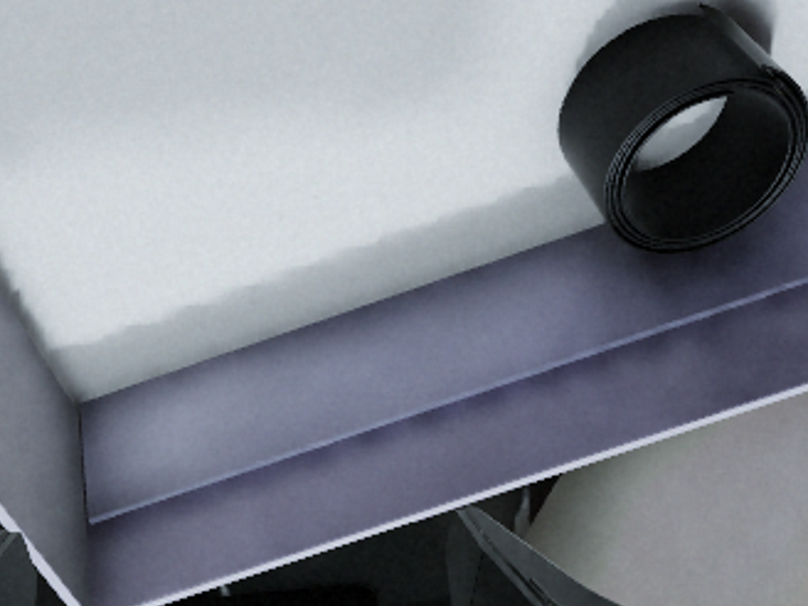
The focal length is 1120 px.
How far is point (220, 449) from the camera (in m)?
0.23
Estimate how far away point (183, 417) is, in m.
0.24
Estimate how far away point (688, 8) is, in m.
0.21
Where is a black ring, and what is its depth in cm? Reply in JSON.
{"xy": [762, 107], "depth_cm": 21.5}
